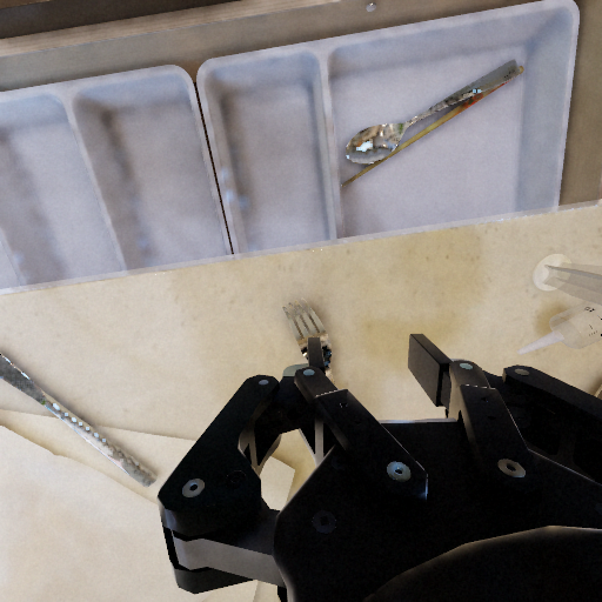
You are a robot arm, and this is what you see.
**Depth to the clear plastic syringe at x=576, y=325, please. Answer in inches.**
8.6

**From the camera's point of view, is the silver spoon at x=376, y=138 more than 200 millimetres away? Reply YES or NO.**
YES

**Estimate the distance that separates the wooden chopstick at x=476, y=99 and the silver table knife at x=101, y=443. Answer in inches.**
20.2

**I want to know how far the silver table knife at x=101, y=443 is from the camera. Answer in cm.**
25.7

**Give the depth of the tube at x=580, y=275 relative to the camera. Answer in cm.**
20.1

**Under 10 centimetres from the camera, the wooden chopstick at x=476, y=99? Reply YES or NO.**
NO

